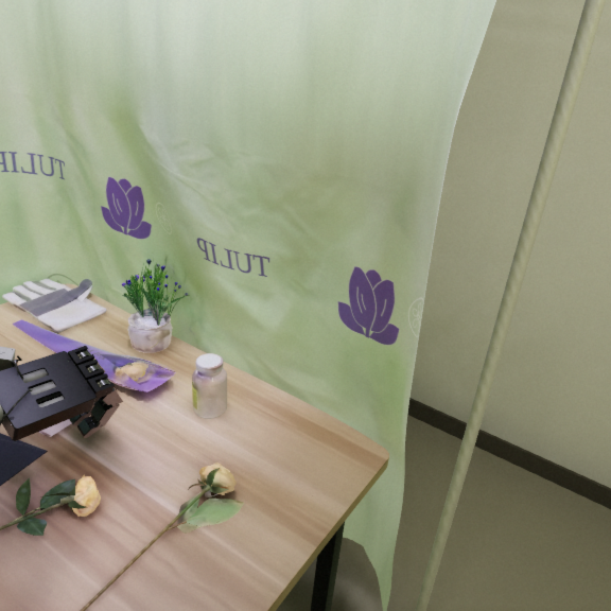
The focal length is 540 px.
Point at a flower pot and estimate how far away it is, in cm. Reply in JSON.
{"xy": [143, 329], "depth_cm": 117.4}
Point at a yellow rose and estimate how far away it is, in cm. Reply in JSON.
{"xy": [86, 490], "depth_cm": 82.7}
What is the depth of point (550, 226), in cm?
171.8
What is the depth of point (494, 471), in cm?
205.0
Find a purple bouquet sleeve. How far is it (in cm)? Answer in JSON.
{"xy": [119, 364], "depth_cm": 110.3}
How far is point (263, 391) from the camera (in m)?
1.134
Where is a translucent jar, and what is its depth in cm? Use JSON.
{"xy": [203, 401], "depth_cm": 102.0}
